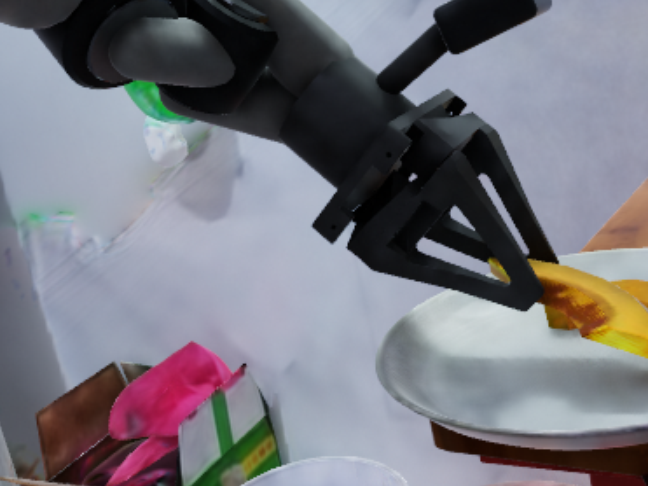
Find the depth of the pink cloth at (142, 408). 120 cm
distance the curved yellow pumpkin slice at (633, 324) and the pink cloth at (142, 408) 91 cm
the curved yellow pumpkin slice at (633, 324) or the spot at (481, 315) nearer to camera the curved yellow pumpkin slice at (633, 324)
what depth is the spot at (367, 252) at 42 cm
Is the spot at (130, 55) more distant from the camera than 80 cm? Return a boolean. false
Is the spot at (495, 373) at less than 30 cm from the camera? Return a boolean. false
